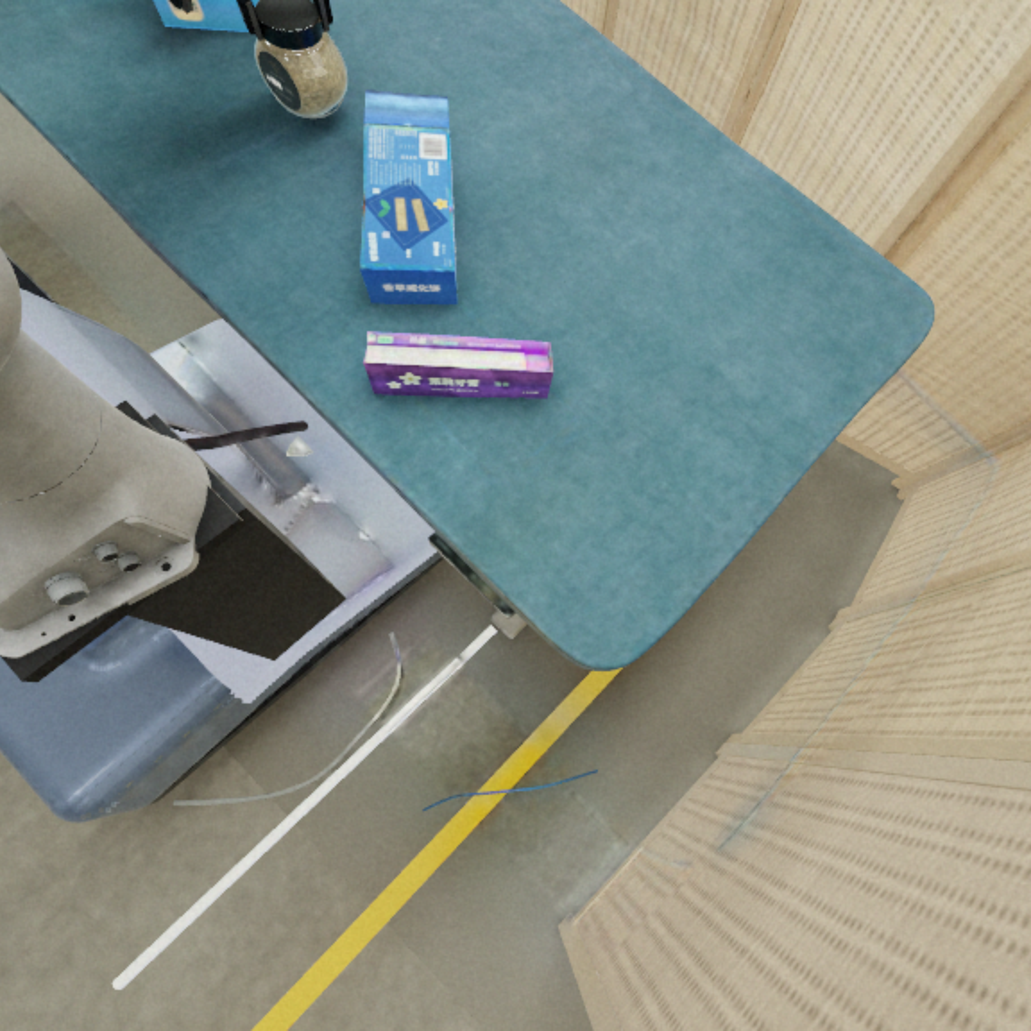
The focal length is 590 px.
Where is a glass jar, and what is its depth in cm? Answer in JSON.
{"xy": [301, 93], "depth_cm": 68.1}
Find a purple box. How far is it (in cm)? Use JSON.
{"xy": [408, 357], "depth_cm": 59.1}
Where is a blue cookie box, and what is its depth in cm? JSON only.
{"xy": [389, 271], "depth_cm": 62.6}
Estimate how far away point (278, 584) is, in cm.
74.5
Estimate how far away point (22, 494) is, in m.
0.40
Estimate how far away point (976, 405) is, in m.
1.31
